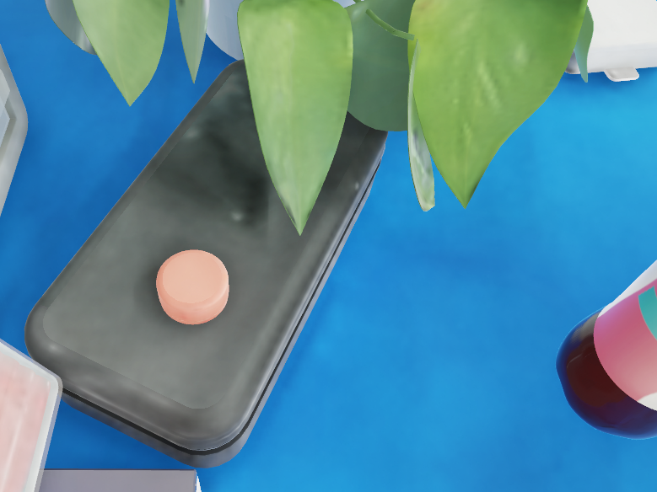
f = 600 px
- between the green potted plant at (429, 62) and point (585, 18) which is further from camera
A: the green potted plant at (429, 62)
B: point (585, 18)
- B
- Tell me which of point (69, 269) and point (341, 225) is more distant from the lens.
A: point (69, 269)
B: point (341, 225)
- B
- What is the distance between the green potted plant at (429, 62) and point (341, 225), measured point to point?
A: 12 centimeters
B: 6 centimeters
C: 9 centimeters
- C
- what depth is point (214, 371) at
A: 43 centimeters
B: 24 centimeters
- B
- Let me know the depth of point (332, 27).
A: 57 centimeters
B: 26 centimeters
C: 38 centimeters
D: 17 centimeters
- B
